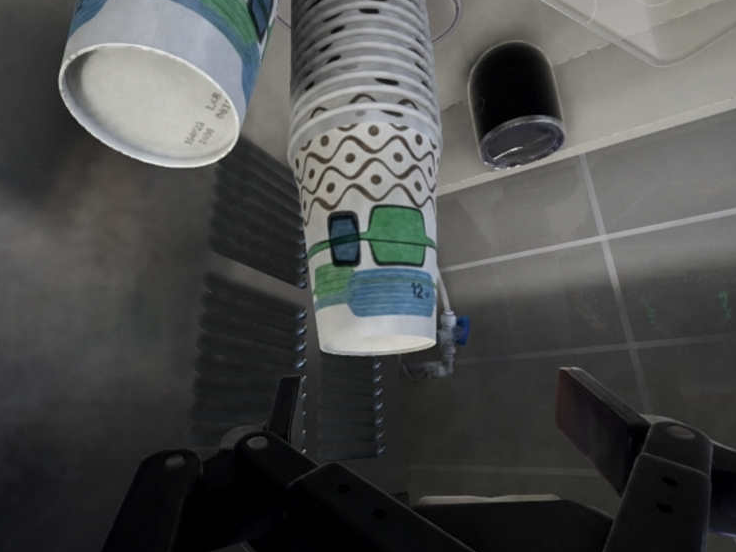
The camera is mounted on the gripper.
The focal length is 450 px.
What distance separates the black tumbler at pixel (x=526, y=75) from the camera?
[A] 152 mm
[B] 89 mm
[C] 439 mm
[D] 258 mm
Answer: [C]
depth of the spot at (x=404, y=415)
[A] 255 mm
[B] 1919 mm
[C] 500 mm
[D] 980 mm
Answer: [C]
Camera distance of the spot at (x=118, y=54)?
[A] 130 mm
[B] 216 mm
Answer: [A]
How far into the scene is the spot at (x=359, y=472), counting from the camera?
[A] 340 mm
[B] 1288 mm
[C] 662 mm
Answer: [A]
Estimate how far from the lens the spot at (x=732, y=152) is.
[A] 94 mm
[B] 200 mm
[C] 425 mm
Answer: [C]
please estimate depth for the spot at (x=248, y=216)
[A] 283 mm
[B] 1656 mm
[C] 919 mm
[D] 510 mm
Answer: [A]
